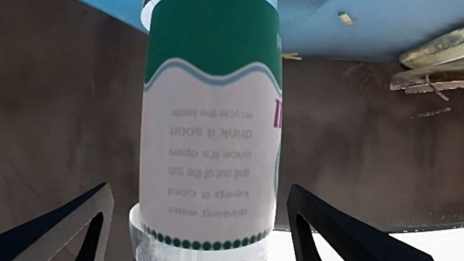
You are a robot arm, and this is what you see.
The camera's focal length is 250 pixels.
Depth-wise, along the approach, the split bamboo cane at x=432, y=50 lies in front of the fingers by 6.4 cm.
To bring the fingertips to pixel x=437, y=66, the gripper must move 21.1 cm to the right, 6.6 cm up and 7.1 cm forward.
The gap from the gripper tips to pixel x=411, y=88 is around 25.4 cm.
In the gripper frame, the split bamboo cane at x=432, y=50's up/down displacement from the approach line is 8.0 cm up.
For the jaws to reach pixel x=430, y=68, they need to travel 20.8 cm to the right, 6.2 cm up and 7.5 cm forward.
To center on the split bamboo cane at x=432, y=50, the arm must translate right.
